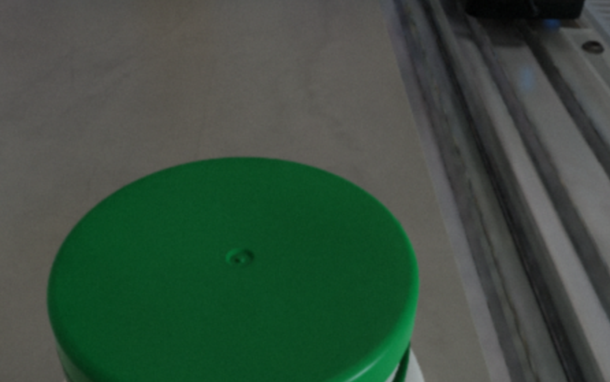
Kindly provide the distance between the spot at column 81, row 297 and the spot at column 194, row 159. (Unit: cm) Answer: Roughly 20.7 cm.
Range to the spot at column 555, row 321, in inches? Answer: 9.4 in.
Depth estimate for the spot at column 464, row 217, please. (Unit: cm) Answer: Roughly 29.4 cm.
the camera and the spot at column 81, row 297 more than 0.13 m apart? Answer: No
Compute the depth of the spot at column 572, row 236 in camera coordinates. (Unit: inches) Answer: About 10.1 in from the camera.
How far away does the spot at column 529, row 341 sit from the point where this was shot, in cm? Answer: Maybe 22.7 cm.
